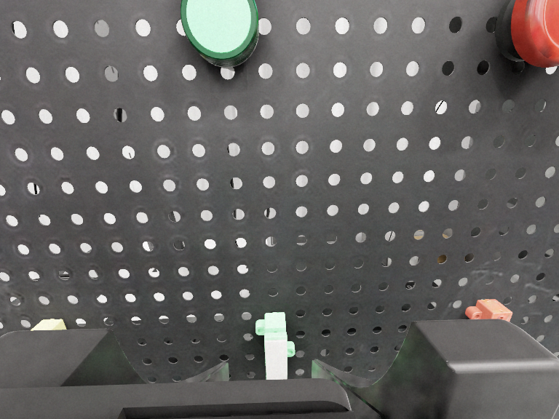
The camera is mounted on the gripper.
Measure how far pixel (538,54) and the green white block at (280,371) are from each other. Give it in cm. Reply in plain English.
Looks like 18.1cm.
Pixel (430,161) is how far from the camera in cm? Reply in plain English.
Estimated at 12.2cm.
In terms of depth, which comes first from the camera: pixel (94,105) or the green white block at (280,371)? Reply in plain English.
Pixel (94,105).
